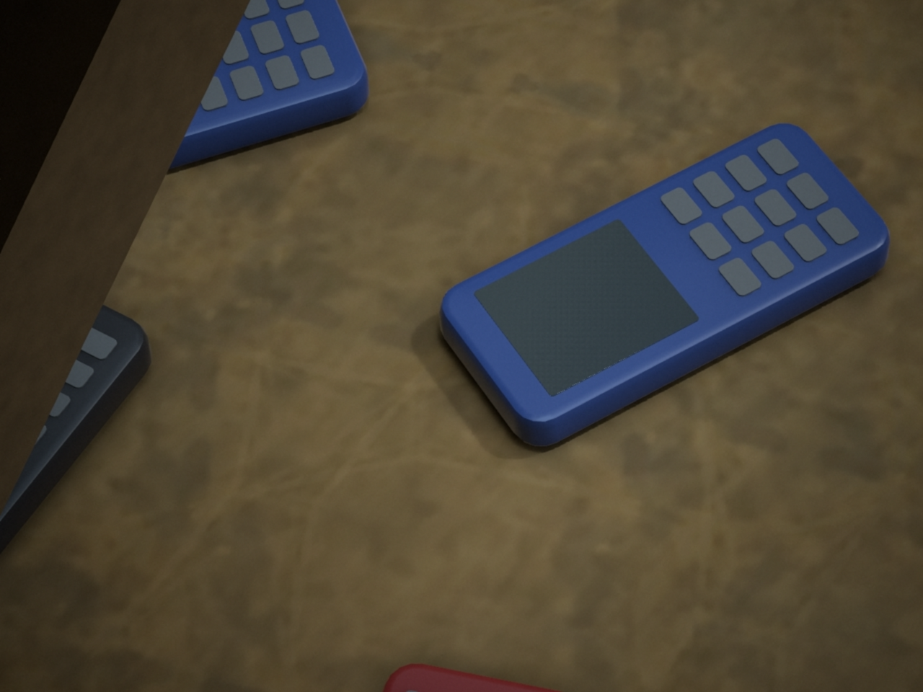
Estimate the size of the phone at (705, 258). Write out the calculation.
Actual size ~ 11.3 cm
Edge pixels: (475, 380), (850, 182)
Size in pixels = sqrt((850 - 475)**2 + (380 - 182)**2) = 424 px
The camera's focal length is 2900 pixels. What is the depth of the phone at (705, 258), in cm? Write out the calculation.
Depth = focal length * actual size / size in pixels = 2900 * 11.3 / 424 = 77.3 cm
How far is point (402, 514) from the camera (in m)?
0.714
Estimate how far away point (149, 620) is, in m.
0.700
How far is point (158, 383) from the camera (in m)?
0.740
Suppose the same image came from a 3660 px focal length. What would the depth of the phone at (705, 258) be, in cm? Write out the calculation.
Depth = focal length * actual size / size in pixels = 3660 * 11.3 / 424 = 97.5 cm
